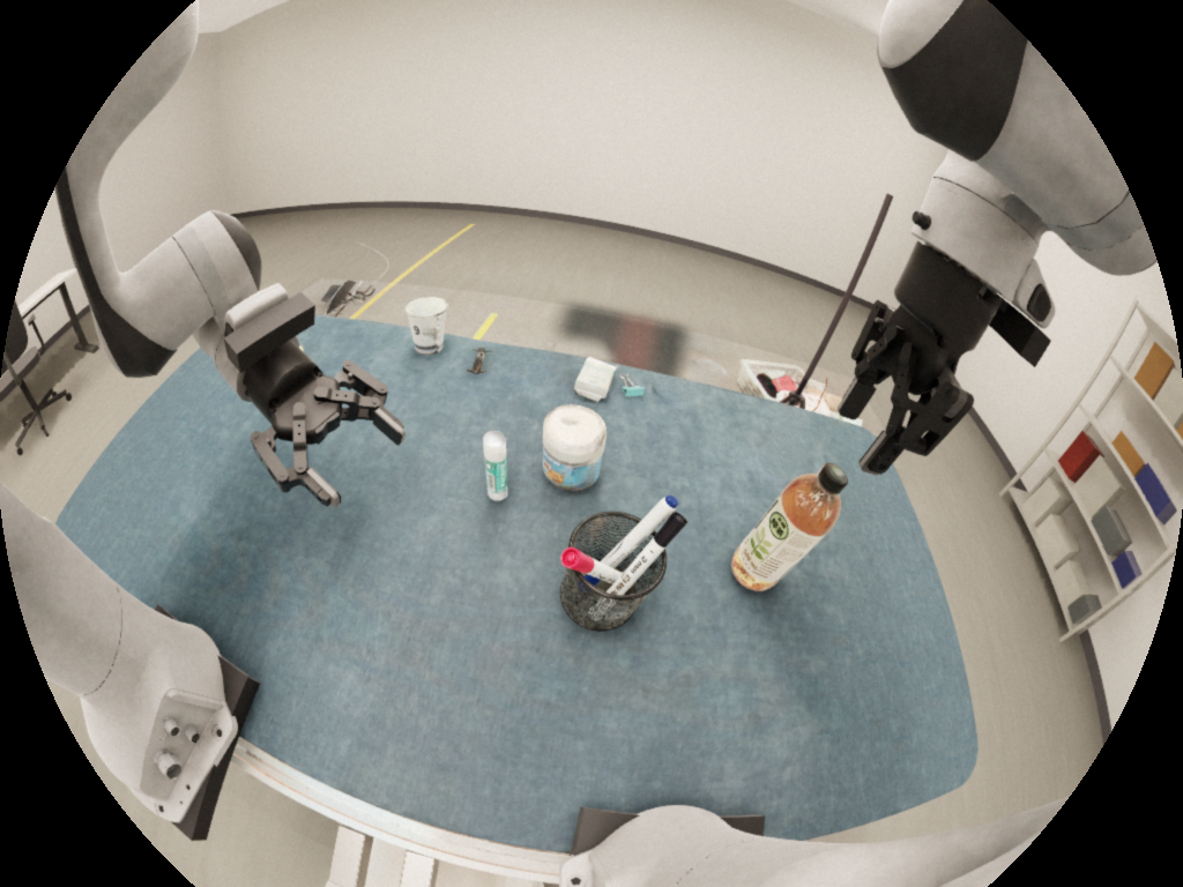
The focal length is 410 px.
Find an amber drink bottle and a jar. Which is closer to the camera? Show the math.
Amber drink bottle: at (798, 529), depth ≈ 35.4 cm
Jar: at (575, 481), depth ≈ 49.8 cm
Depths: 35.4 < 49.8
Answer: amber drink bottle
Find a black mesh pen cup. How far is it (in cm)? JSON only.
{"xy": [625, 612], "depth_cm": 35.7}
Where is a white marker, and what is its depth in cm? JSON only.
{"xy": [622, 550], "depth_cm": 37.5}
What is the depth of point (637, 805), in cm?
26.5
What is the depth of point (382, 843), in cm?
46.9
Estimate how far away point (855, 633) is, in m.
0.412
